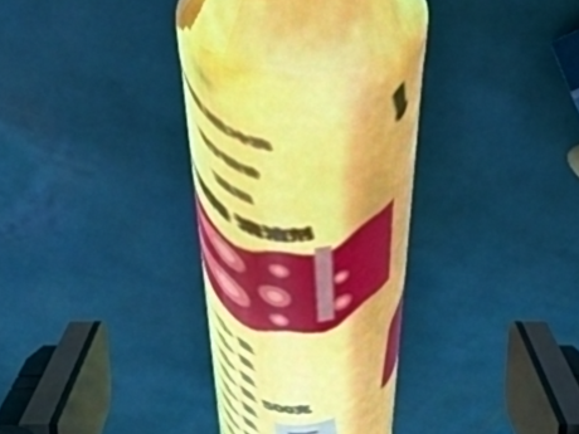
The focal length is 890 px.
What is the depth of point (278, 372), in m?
0.24
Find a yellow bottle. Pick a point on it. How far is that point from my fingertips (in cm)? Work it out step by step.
Where the fingertips would meet: pixel (307, 343), depth ≈ 19.5 cm
Yellow bottle: pixel (339, 150), depth ≈ 19.6 cm
Ahead = object depth − fingertip depth = 19.6 − 19.5 = 0.1 cm
Right of the fingertips ≈ 0.7 cm
Down from the fingertips ≈ -4.3 cm
Straight-line distance = √(ahead² + right² + down²) = √(0.1² + 0.7² + (-4.3)²) = 4.4 cm
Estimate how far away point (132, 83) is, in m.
0.26
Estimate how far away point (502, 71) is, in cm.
25.3
